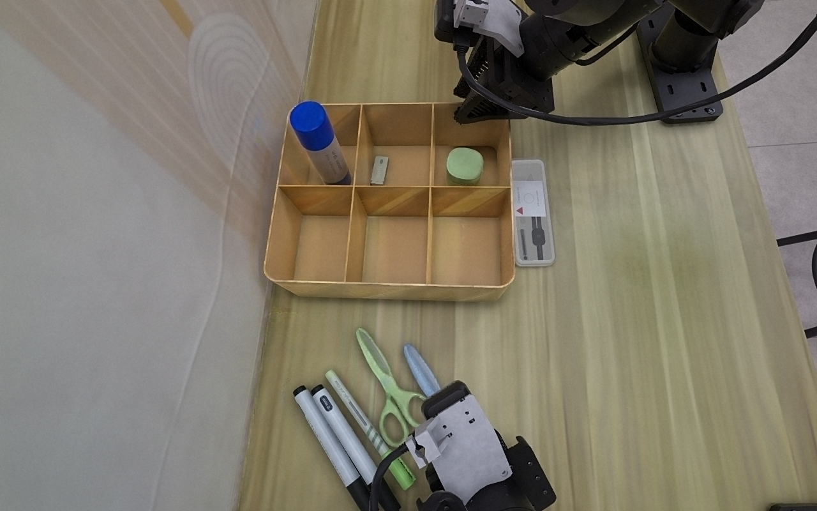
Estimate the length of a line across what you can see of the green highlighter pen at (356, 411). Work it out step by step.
Actual size ≈ 10.2 cm
Edges: (328, 371), (385, 452)
Size in pixels = √((385 - 328)² + (452 - 371)²) = 99 px
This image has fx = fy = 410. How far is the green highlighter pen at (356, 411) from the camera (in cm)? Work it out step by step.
Depth = focal length · actual size / size in pixels = 410 · 10.2 / 99 = 42.2 cm
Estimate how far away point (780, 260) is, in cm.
45.9
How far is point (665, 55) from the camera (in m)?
0.52
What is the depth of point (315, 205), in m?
0.49
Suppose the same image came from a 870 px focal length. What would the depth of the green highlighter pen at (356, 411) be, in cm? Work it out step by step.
Depth = focal length · actual size / size in pixels = 870 · 10.2 / 99 = 89.6 cm
